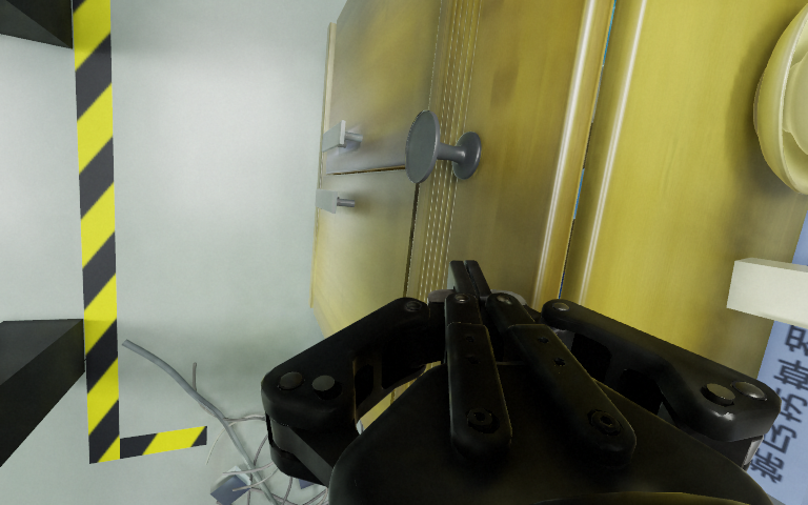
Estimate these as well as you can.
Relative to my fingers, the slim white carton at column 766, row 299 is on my right.
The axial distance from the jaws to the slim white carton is 0.02 m.
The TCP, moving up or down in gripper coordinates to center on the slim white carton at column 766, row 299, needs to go 0.02 m down.
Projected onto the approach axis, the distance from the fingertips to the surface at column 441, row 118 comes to 0.12 m.
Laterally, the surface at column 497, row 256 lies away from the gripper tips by 0.02 m to the right.
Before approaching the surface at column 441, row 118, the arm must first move 0.00 m to the left and 0.07 m up.
